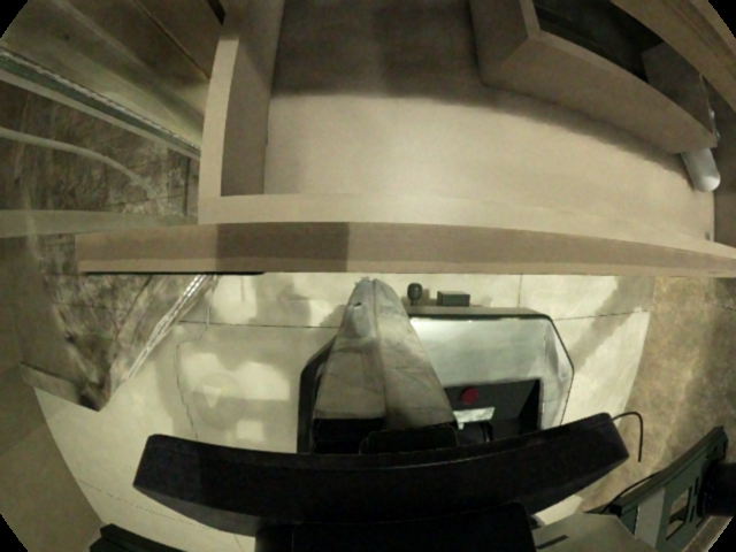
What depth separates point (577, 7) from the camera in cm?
31.6

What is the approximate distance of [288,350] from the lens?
61.3 centimetres

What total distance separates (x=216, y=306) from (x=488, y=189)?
22.06 inches

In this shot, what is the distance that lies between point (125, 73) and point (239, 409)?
690 mm

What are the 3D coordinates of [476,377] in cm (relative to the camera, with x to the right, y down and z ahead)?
(14.5, 13.6, 37.0)

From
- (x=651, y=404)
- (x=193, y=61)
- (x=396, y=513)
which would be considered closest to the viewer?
(x=396, y=513)

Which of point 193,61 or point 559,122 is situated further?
point 559,122

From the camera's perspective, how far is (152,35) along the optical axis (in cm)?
17.6

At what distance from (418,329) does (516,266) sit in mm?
252

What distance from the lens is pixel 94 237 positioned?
0.097 m

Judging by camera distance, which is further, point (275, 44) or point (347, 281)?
point (347, 281)

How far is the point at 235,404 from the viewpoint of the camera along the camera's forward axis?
62.5 centimetres

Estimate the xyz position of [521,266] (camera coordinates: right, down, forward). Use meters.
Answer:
(0.062, -0.004, 0.112)

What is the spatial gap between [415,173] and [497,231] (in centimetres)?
23.0

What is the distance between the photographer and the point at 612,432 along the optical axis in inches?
1.68

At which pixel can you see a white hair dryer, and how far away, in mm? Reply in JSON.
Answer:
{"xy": [688, 155], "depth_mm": 306}

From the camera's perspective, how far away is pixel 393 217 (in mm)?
206

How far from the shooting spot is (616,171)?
1.092 feet
